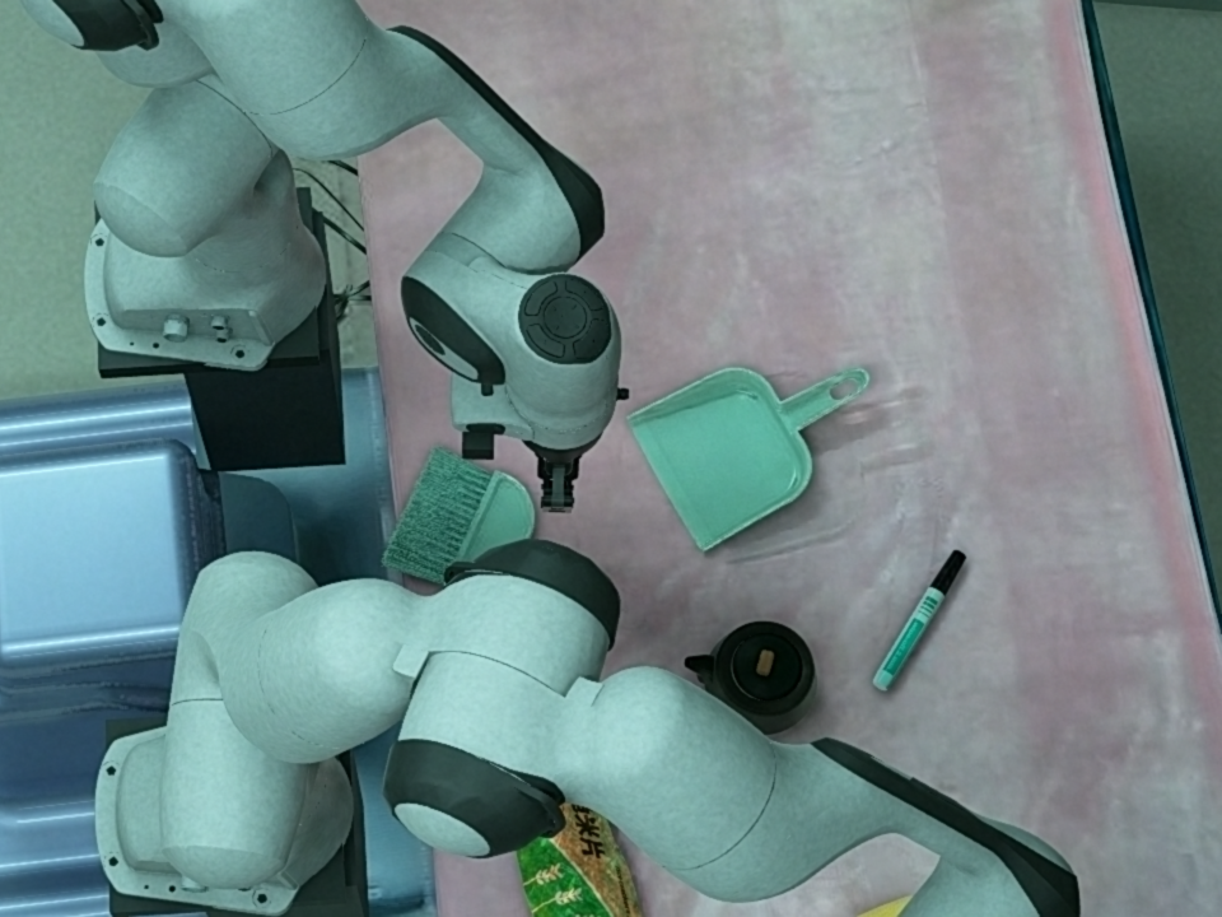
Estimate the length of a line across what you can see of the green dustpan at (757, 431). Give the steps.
Actual span ≈ 21.0 cm
Edges: (662, 486), (864, 370)
Apparent span = √((864 − 662)² + (486 − 370)²) = 233 px
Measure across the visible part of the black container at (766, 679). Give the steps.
Actual span ≈ 9.9 cm
Edges: (728, 634), (800, 720)
Apparent span = √((800 − 728)² + (720 − 634)²) = 112 px
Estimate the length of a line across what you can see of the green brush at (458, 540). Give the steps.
Actual span ≈ 11.1 cm
Edges: (440, 583), (488, 472)
Apparent span = √((488 − 440)² + (583 − 472)²) = 121 px
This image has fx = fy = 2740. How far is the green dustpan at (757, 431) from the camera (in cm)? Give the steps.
Depth = focal length × actual span ÷ apparent span = 2740 × 21.0 ÷ 233 = 247.0 cm
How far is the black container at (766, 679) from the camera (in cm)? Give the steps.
Depth = focal length × actual span ÷ apparent span = 2740 × 9.9 ÷ 112 = 242.2 cm
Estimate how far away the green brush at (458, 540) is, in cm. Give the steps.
Depth = focal length × actual span ÷ apparent span = 2740 × 11.1 ÷ 121 = 251.4 cm
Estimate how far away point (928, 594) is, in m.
2.43
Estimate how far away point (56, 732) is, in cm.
256.6
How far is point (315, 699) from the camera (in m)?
1.82
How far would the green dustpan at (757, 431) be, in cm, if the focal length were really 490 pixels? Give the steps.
Depth = focal length × actual span ÷ apparent span = 490 × 21.0 ÷ 233 = 44.2 cm
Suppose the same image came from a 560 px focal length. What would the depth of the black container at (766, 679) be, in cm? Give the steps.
Depth = focal length × actual span ÷ apparent span = 560 × 9.9 ÷ 112 = 49.5 cm
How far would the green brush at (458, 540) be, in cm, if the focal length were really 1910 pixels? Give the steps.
Depth = focal length × actual span ÷ apparent span = 1910 × 11.1 ÷ 121 = 175.2 cm
